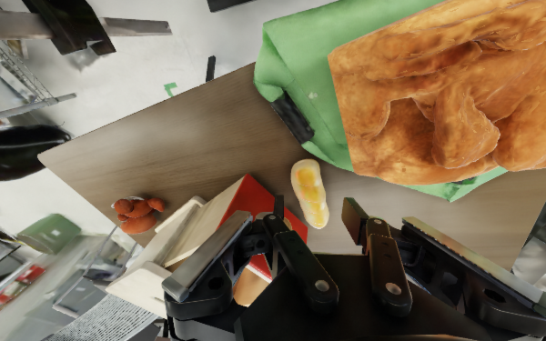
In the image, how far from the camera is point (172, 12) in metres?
0.779

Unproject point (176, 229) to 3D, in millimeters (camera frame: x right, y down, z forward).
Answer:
(-121, 75, 247)

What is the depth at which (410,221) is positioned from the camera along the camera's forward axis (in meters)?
0.111

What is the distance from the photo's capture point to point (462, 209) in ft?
0.671

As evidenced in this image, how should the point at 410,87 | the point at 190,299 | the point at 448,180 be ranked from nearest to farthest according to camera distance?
1. the point at 190,299
2. the point at 410,87
3. the point at 448,180

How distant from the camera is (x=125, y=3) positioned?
79.9 centimetres

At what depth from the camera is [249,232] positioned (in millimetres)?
115

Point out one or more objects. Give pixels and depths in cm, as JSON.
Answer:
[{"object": "yellow bread roll toy", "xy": [309, 168], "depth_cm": 19.5}, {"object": "plush toy", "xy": [129, 213], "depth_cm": 29.2}]

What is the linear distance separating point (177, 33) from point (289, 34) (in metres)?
0.926

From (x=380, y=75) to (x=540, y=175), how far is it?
0.211 meters

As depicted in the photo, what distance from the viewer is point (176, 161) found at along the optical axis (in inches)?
10.03

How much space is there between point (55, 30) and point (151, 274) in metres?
0.241

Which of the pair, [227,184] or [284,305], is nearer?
[284,305]

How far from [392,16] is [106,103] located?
4.741ft

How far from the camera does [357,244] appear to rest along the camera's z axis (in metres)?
0.131

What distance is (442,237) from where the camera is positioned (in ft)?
0.315

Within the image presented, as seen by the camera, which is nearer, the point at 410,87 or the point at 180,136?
the point at 410,87

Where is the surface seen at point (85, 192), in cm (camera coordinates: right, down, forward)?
(-32.5, 3.8, 34.8)
